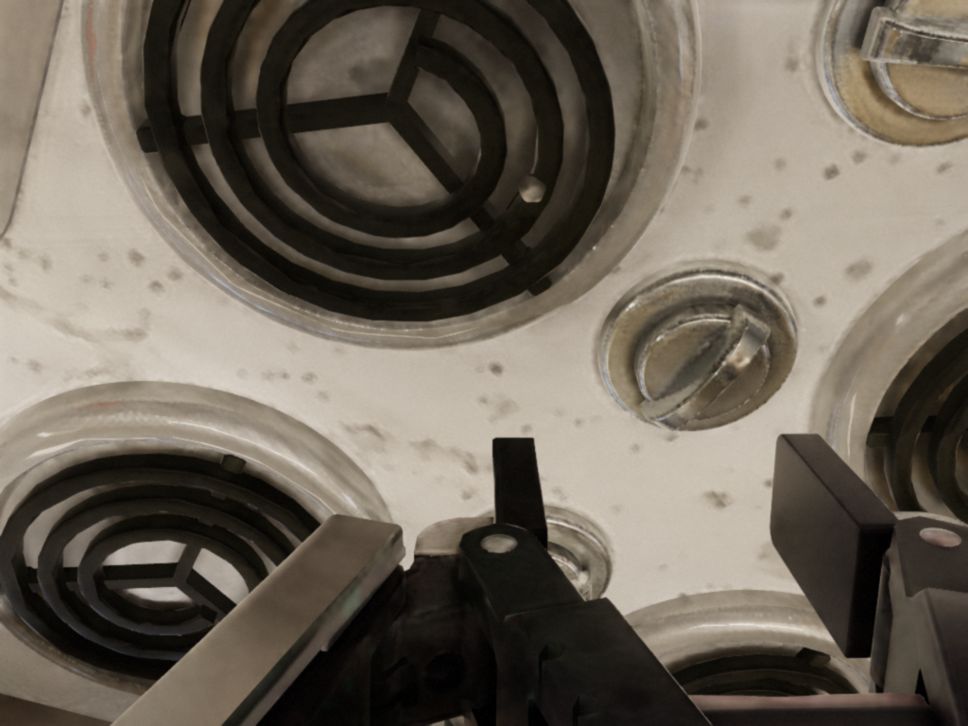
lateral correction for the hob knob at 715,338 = right
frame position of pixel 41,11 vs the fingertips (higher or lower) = higher
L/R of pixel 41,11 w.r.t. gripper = left
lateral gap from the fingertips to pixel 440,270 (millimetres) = left by 40
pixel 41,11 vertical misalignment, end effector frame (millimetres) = up by 80
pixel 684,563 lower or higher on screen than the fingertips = lower
